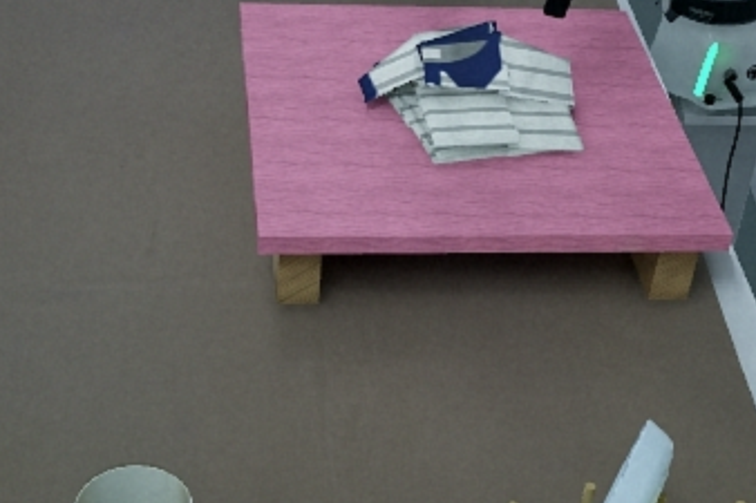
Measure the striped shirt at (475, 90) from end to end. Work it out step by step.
True size ≈ 21.6 cm
Opposite edges: (364, 100), (572, 82)
Apparent size = √((572 - 364)² + (100 - 82)²) = 209 px
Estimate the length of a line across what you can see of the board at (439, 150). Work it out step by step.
True size ≈ 44.8 cm
Opposite edges: (250, 153), (690, 148)
Apparent size = √((690 - 250)² + (153 - 148)²) = 440 px
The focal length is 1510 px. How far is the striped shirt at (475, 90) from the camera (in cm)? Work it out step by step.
Depth = focal length × true size / apparent size = 1510 × 21.6 / 209 = 156.1 cm
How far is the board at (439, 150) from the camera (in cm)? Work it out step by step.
Depth = focal length × true size / apparent size = 1510 × 44.8 / 440 = 153.7 cm
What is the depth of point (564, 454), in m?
1.320
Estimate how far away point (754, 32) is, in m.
1.960
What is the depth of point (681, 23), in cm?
196.1
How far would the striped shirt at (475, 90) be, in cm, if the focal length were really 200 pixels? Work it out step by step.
Depth = focal length × true size / apparent size = 200 × 21.6 / 209 = 20.7 cm
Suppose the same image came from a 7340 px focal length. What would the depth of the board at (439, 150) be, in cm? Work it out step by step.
Depth = focal length × true size / apparent size = 7340 × 44.8 / 440 = 747.3 cm
